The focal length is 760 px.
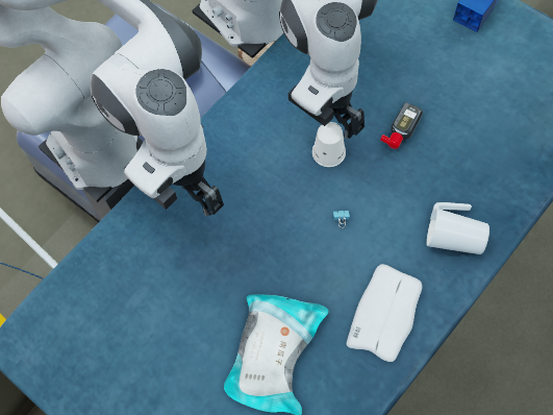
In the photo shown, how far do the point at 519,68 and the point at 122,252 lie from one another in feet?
3.241

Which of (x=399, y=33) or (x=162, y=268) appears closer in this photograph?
(x=162, y=268)

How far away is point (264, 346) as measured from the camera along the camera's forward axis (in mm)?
1485

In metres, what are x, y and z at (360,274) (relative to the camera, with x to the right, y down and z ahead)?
(0.174, 0.139, 1.574)

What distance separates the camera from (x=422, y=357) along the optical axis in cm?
150.2

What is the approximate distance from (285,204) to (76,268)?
18.45 inches

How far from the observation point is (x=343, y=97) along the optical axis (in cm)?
142.1

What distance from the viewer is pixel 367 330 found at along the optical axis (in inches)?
59.72

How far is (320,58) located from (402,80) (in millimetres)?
499

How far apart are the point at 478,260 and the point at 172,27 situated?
2.722 ft

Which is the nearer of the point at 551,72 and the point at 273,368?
the point at 273,368

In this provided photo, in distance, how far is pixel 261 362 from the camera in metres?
1.476

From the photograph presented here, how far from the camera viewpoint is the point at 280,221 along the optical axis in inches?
64.09

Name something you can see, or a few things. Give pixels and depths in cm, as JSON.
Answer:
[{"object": "black bottle", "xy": [411, 117], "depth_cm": 168.2}, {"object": "white paper cup", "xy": [332, 140], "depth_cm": 160.7}, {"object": "blue box", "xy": [473, 0], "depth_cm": 175.6}]

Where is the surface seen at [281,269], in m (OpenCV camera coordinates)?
(0.011, 0.130, 1.585)

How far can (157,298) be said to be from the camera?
1.569 m

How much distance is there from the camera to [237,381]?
4.844 feet

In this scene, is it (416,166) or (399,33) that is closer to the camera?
(416,166)
